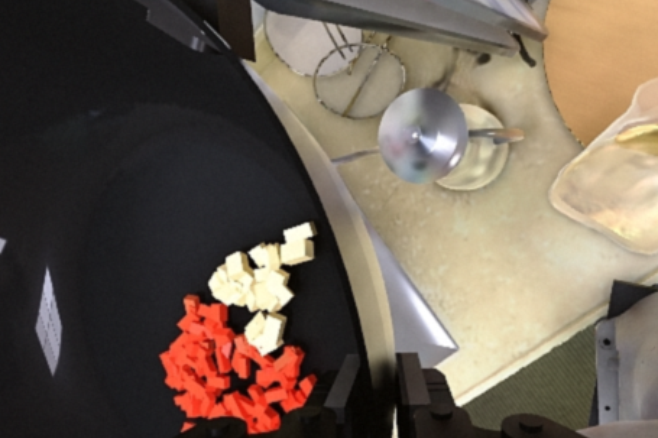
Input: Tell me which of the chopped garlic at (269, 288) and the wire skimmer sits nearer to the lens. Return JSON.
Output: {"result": "chopped garlic"}
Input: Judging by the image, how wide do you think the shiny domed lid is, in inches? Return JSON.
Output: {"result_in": 3.6}
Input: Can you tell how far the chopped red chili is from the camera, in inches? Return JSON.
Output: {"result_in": 8.3}
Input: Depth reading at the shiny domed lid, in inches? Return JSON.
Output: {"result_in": 18.7}
